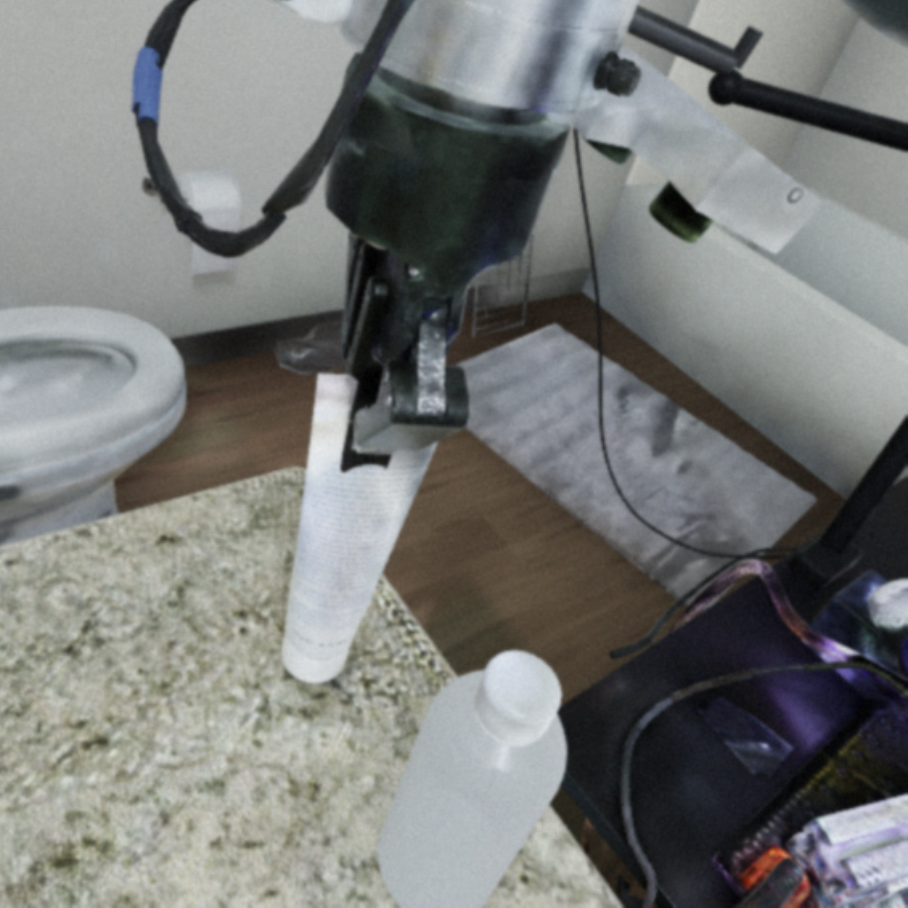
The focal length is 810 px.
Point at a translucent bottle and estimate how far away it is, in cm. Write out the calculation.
Location: (441, 860)
Opposite edges: (405, 767), (526, 838)
Apparent size = √((526 − 405)² + (838 − 767)²) = 140 px
True size ≈ 5.5 cm
Distance = focal length × true size / apparent size = 810 × 5.5 / 140 = 31.8 cm
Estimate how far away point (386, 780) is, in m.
0.417
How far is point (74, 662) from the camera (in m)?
0.433
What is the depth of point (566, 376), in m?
2.279
